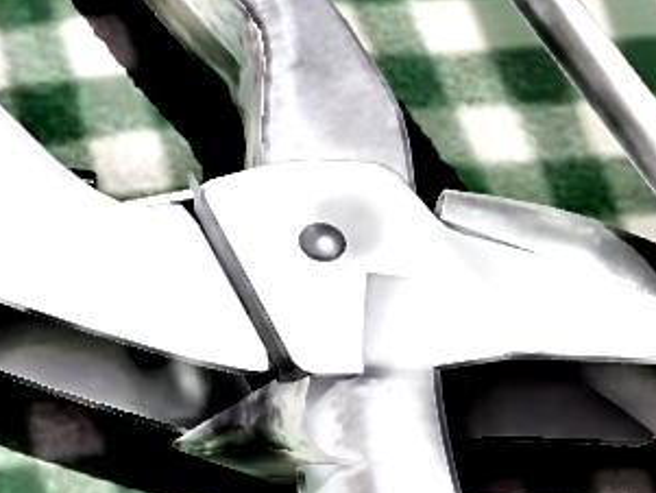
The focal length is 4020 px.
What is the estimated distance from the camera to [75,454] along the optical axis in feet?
1.444

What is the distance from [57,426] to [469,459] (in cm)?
4.6

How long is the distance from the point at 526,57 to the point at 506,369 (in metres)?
0.047

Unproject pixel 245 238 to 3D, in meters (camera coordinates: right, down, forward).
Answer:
(-0.009, -0.001, 0.436)

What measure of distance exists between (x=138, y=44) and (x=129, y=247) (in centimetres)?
4.5

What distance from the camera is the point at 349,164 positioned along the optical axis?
44.3 cm

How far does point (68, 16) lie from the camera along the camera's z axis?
47.4 cm

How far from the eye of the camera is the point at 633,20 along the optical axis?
1.594 ft

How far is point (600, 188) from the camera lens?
471mm

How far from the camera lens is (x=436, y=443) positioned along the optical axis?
42.4 centimetres

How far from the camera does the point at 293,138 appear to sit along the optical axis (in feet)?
1.457

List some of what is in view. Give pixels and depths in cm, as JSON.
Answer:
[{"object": "red handled hole punch pliers", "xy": [415, 334], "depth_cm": 43.1}]

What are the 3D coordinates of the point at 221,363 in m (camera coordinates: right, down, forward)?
(-0.011, 0.012, 0.428)

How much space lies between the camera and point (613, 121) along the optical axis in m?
0.440

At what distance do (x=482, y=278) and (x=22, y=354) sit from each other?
0.168 ft
